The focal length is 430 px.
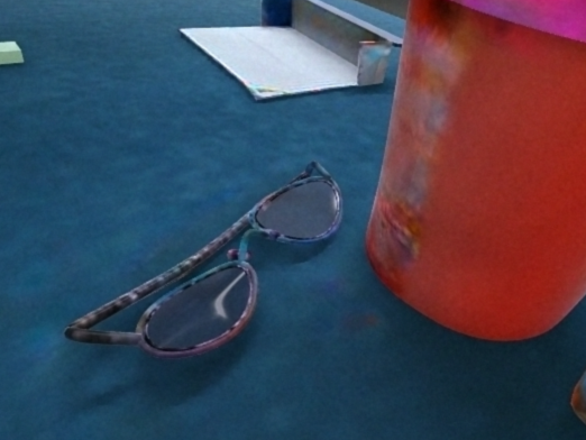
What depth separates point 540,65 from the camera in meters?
0.090

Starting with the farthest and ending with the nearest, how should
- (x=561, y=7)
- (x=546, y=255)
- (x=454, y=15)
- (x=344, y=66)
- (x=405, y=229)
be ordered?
(x=344, y=66), (x=405, y=229), (x=546, y=255), (x=454, y=15), (x=561, y=7)

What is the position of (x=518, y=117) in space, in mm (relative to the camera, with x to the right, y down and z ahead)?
(54, -25, 99)

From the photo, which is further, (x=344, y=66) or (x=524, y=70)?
(x=344, y=66)

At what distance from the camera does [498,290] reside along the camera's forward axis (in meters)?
0.138

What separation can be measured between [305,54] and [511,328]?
0.983 feet

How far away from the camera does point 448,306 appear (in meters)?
0.150

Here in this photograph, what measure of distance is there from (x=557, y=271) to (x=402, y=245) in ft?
0.162

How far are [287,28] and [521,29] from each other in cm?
38.2

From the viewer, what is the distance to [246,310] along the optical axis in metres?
0.143

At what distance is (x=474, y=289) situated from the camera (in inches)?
5.55

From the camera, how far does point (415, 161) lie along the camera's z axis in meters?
0.129

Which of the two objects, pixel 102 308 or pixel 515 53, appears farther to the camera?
pixel 102 308

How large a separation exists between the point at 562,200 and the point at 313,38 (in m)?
0.350

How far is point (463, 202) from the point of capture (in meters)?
0.121

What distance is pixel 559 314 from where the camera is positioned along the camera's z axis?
0.492 feet

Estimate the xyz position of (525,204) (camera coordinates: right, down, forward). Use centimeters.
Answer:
(6.3, -0.4, 11.2)
